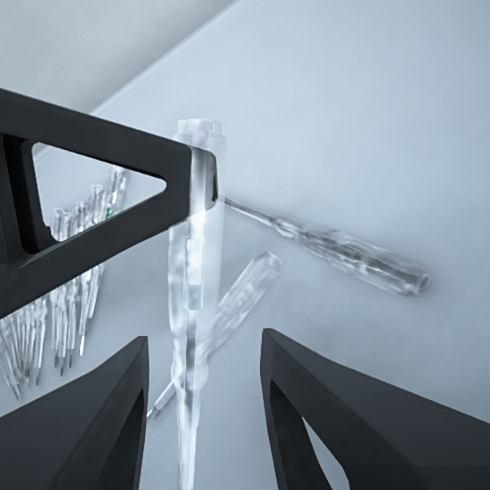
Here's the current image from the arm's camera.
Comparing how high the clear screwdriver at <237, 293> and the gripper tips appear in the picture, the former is higher.
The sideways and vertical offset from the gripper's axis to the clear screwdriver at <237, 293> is 2.5 cm to the right and 5.1 cm down.
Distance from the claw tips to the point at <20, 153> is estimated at 8.3 cm.
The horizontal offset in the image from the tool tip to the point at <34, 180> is 5.6 cm to the left.
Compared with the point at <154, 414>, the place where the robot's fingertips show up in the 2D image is higher.
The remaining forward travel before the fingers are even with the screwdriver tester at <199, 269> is 1.6 cm.
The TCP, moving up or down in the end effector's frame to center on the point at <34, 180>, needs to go 3.8 cm up.
